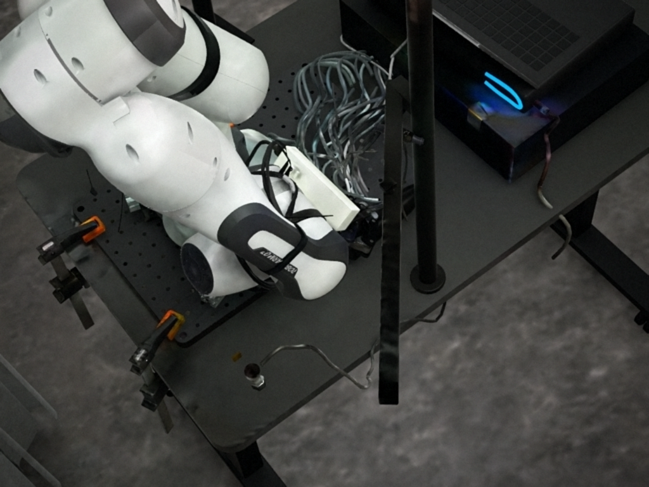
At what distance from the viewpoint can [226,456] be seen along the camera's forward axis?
2397 millimetres

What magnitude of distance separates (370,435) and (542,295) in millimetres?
531

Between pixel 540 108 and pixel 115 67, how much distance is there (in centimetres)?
78.8

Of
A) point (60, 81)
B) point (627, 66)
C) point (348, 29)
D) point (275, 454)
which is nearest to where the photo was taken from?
point (60, 81)

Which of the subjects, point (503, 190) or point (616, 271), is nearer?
point (503, 190)

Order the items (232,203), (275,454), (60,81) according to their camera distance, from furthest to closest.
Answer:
(275,454)
(232,203)
(60,81)

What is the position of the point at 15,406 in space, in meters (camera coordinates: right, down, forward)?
(-0.641, 0.339, 2.378)

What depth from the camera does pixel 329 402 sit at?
2.547 metres

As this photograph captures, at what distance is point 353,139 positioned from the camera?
1735 mm

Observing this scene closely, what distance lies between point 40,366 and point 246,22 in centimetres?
114.2

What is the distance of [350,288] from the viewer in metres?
1.653

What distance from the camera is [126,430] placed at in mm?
2540

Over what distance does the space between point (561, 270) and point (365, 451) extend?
2.118ft

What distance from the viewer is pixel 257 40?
1.919 metres

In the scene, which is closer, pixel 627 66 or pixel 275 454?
pixel 627 66

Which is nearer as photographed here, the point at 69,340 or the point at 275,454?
the point at 275,454

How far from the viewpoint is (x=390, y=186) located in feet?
4.065

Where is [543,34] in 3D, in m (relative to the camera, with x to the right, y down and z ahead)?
(0.326, -0.311, 1.704)

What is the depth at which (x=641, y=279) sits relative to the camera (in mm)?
2575

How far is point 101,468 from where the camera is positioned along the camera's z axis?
98.20 inches

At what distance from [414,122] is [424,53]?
124 mm

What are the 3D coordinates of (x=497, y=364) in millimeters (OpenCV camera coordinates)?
(390, 271, 2575)

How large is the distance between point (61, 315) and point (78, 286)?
98.1 centimetres
